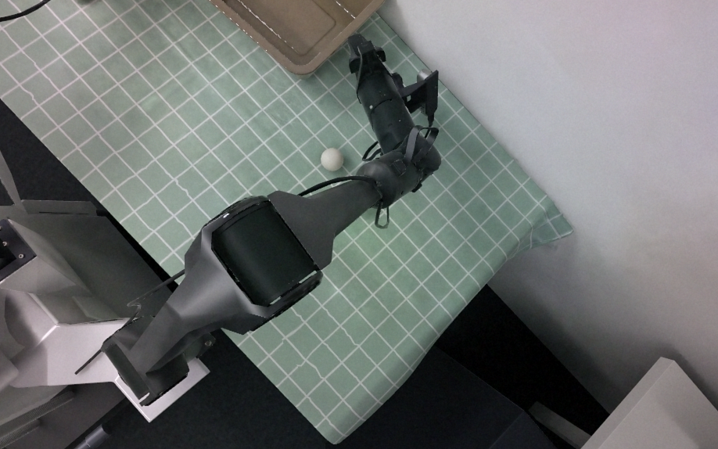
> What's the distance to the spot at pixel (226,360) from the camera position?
Roughly 1.307 metres.
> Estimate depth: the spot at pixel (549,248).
Roughly 0.863 metres.
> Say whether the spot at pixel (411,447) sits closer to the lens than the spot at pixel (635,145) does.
No.
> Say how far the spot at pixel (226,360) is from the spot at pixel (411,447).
Roughly 0.715 metres.
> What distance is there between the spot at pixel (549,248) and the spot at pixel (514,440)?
Roughly 0.422 metres.
